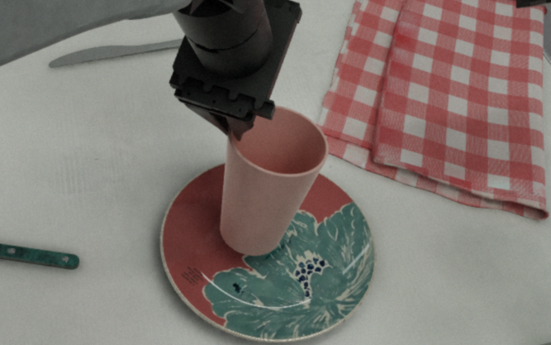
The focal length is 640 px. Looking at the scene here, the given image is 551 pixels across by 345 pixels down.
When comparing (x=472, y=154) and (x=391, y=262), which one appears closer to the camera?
(x=391, y=262)

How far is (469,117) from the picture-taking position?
0.831m

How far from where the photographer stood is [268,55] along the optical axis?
0.467m

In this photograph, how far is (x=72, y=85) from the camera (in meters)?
0.761

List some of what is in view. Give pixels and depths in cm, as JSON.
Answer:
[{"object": "grey table knife", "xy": [102, 55], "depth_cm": 79.6}, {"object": "pink cup", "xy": [279, 159], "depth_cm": 60.5}]

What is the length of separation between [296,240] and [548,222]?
319 mm

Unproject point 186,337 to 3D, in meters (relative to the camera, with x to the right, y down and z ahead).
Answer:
(-0.081, 0.151, 0.586)

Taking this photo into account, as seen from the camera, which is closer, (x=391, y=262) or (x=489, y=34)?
(x=391, y=262)

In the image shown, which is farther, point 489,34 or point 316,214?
point 489,34

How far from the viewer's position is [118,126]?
0.733 meters

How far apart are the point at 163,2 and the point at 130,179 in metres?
0.426

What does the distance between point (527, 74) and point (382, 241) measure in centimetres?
39.3

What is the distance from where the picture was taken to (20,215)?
25.23 inches

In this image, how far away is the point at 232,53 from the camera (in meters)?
0.423

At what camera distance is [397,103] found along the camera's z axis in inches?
32.46

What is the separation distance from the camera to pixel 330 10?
37.11 inches

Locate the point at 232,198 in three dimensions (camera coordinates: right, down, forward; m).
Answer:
(-0.037, 0.022, 0.560)

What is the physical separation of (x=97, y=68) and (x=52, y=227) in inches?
9.09
